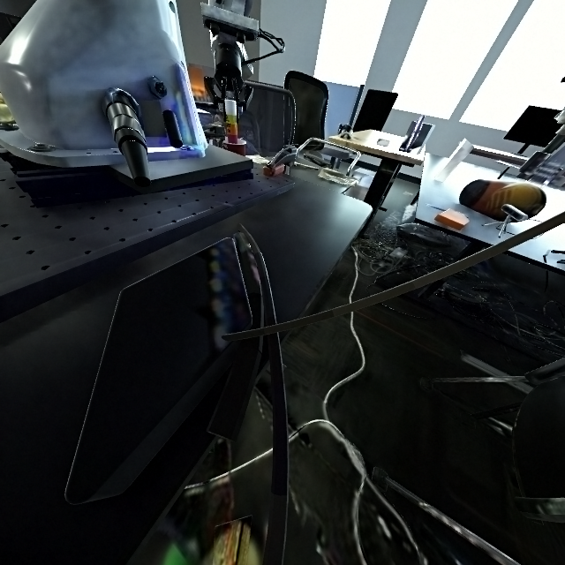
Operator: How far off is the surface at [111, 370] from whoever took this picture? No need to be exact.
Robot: 8 centimeters
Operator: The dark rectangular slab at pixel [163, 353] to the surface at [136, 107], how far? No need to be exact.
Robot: 25 centimeters
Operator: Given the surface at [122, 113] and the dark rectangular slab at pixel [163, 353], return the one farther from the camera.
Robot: the surface at [122, 113]
